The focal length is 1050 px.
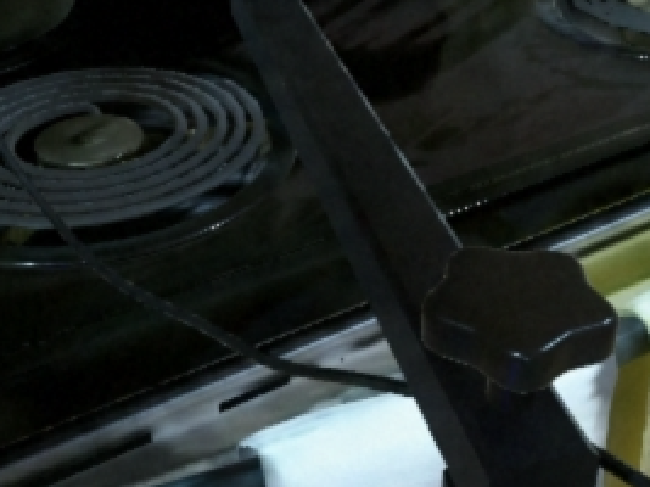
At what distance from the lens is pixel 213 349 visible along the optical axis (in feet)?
1.623

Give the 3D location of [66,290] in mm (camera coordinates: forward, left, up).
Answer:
(500, 121, -22)

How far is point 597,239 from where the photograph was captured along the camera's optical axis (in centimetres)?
61.5

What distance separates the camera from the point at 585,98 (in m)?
0.661

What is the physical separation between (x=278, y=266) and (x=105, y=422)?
10.6cm

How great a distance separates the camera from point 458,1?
80.8 cm

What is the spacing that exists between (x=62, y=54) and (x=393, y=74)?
0.763ft

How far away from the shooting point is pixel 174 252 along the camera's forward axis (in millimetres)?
526

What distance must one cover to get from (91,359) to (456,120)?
0.932 ft

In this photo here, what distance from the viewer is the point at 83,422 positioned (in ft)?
1.592

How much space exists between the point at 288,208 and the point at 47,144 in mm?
150

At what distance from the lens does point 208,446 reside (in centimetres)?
52.2

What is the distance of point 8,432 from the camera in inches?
17.91

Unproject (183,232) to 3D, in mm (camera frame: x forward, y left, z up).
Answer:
(532, 71, 6)

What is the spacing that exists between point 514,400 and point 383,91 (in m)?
0.504

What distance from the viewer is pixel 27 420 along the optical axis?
457mm

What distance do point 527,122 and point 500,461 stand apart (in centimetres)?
47.7

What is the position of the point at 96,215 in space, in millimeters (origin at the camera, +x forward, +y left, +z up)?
(531, 115, 14)
